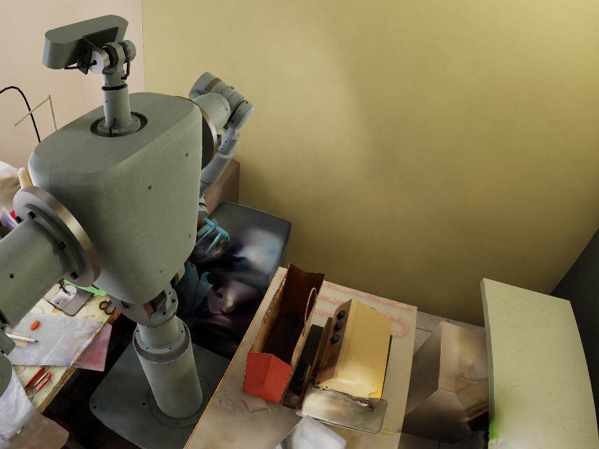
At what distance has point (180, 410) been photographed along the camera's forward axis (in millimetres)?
1061

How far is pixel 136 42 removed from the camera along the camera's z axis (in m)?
1.518

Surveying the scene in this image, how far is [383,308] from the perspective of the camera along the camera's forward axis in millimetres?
1188

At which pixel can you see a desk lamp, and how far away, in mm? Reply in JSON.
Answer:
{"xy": [5, 223], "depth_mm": 694}

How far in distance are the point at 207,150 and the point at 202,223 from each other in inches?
34.05

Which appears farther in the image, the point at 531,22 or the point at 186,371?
the point at 531,22

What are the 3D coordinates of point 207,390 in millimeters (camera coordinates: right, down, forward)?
(-342, 666, 1227)

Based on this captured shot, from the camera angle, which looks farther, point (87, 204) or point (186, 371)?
point (186, 371)

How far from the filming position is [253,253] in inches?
53.76

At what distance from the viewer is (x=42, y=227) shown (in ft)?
1.127

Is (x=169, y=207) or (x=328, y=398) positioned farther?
(x=328, y=398)

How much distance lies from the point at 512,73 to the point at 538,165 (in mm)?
468

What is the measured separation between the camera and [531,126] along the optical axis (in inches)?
50.59

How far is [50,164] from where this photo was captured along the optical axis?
1.149 ft

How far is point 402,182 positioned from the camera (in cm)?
164.6

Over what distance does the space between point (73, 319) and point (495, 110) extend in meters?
1.808

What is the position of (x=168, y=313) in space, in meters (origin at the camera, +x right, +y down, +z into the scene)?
(-0.289, 0.207, 0.723)

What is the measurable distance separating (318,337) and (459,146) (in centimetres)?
105.2
